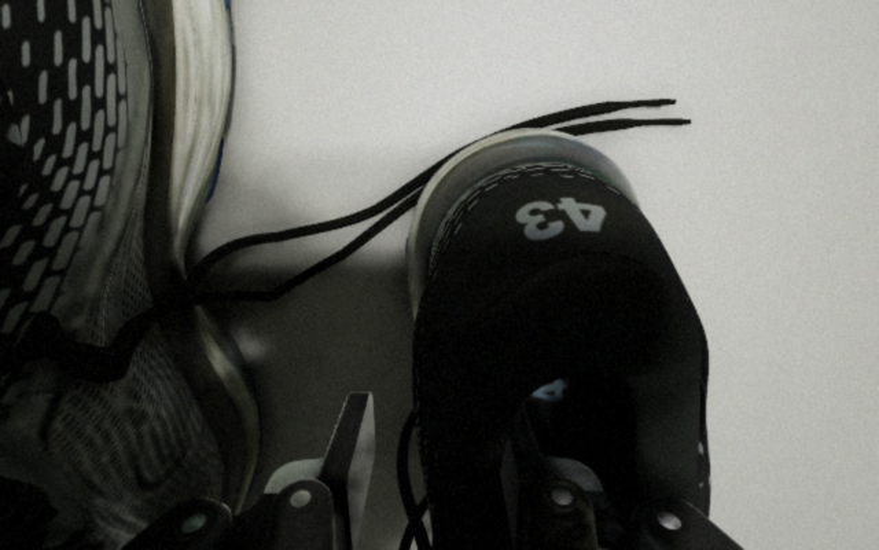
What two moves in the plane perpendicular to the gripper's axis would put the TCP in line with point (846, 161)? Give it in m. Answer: Right: 0.151 m, up: 0.075 m
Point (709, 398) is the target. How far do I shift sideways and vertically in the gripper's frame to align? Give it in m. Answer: Right: 0.119 m, down: 0.025 m
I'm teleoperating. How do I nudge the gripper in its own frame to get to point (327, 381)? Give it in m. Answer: Left: 0.048 m, down: 0.020 m, forward: 0.055 m
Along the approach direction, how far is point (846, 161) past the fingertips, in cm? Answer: ~4.8 cm
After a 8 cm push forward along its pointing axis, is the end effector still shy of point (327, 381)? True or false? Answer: False
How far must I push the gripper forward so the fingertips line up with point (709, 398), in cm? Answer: ~5.0 cm
